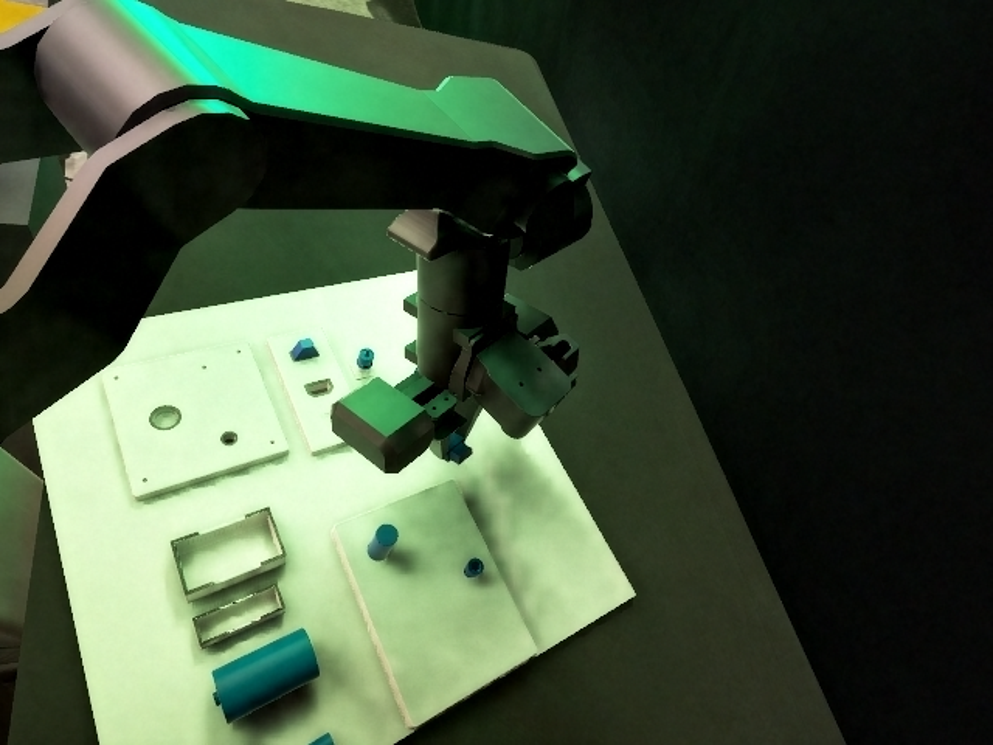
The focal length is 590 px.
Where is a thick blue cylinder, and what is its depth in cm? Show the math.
Position in the image: (255, 669)
Edges: (252, 651), (276, 698)
Span in pixels = √((276 - 252)² + (698 - 651)²) = 53 px
Real span ≈ 3.2 cm
Distance from the camera = focal length × real span / span in pixels = 590 × 3.2 / 53 = 35.6 cm
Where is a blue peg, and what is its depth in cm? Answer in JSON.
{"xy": [374, 550], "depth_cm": 42.6}
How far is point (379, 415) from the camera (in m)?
0.368
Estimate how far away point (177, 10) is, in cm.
74.2
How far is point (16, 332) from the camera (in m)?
0.124
